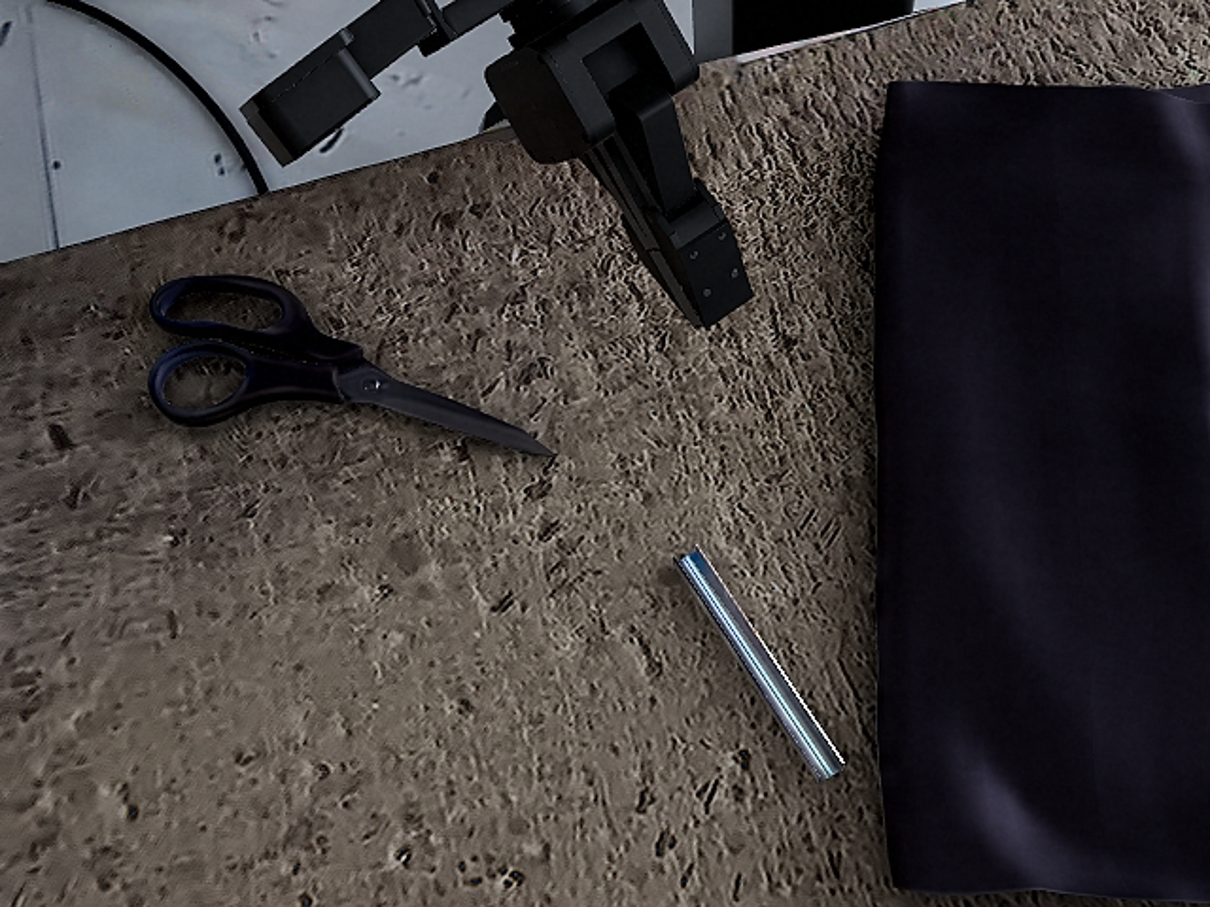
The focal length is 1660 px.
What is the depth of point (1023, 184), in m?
0.828
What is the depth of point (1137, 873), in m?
0.662
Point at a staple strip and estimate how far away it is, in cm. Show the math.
Position in the image: (717, 596)
Endpoints: (686, 555), (832, 774)
Span in pixels = √((832 - 686)² + (774 - 555)²) = 263 px
Real span ≈ 12.0 cm
Depth = focal length × real span / span in pixels = 1660 × 12.0 / 263 = 75.7 cm
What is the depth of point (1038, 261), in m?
0.804
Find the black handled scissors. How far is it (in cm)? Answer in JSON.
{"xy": [293, 335], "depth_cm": 82.3}
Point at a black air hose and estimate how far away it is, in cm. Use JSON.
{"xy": [129, 31], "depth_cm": 207.8}
